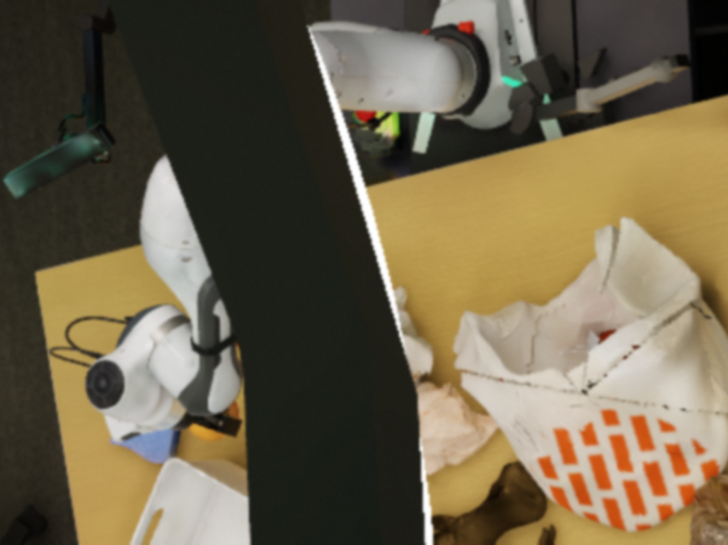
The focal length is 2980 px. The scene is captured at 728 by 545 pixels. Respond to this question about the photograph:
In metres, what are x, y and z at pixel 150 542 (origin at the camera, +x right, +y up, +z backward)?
(-0.324, -0.410, -4.532)

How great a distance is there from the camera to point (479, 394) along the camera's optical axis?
420.9 cm

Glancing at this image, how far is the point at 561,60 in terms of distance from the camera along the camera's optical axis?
446.6 cm

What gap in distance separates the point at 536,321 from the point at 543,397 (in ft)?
0.682

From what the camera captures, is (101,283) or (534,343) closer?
(534,343)

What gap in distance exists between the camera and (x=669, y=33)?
440.1 cm

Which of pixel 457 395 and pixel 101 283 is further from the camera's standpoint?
pixel 101 283

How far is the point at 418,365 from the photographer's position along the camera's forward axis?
4376 mm

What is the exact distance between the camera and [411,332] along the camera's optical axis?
4.418m

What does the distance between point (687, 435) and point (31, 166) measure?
992 millimetres

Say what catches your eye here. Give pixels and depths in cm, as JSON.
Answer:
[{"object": "white patterned bag", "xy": [568, 453], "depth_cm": 419.1}]

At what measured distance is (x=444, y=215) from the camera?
4426 millimetres

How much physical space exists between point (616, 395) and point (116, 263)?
964 mm

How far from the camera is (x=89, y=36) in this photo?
14.039 feet

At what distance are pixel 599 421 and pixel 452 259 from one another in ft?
1.326

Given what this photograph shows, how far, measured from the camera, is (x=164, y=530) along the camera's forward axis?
4.545 meters

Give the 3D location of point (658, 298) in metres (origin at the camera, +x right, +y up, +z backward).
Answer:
(0.406, -0.036, -4.097)
